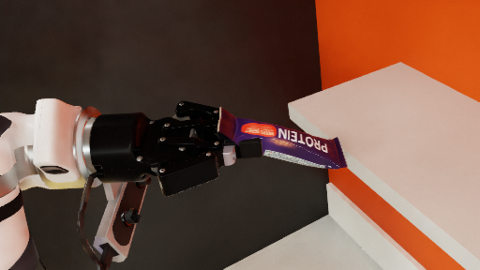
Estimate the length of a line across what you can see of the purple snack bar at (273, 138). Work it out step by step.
Actual size ≈ 14.0 cm
Opposite edges: (217, 124), (345, 157)
Apparent size = √((345 - 217)² + (157 - 124)²) = 132 px
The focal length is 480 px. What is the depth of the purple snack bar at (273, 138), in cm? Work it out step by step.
Distance = focal length × actual size / apparent size = 480 × 14.0 / 132 = 50.9 cm
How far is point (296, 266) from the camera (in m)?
1.06
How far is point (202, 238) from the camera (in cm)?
101.7
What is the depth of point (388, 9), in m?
0.69
